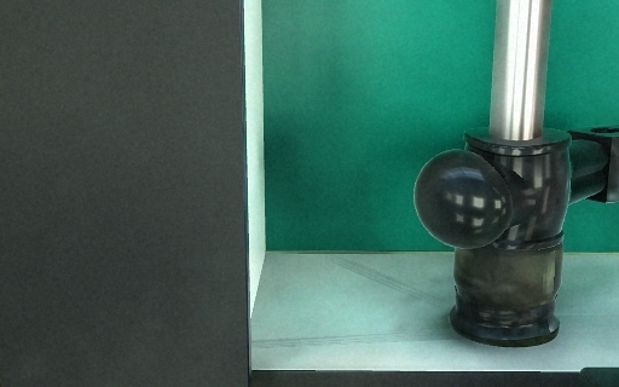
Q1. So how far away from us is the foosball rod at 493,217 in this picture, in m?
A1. 0.235

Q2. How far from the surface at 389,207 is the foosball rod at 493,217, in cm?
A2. 11.0

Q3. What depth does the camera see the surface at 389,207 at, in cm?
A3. 34.3

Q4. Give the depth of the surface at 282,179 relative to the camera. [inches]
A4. 13.4

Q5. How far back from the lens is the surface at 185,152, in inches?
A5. 8.7

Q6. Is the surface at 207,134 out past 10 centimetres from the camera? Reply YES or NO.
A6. YES

